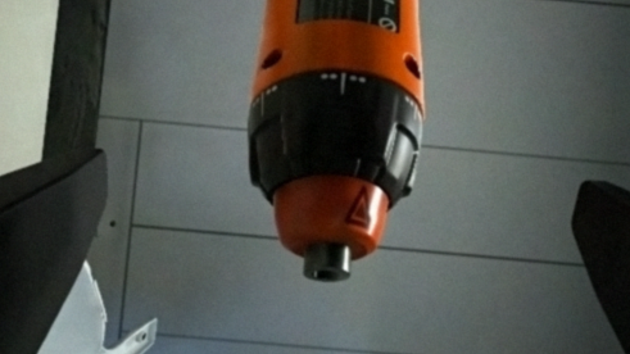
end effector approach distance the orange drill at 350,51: 6 centimeters
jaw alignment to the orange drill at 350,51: right 0 centimeters / up 1 centimeter
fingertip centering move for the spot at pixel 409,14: right 2 centimeters / up 2 centimeters
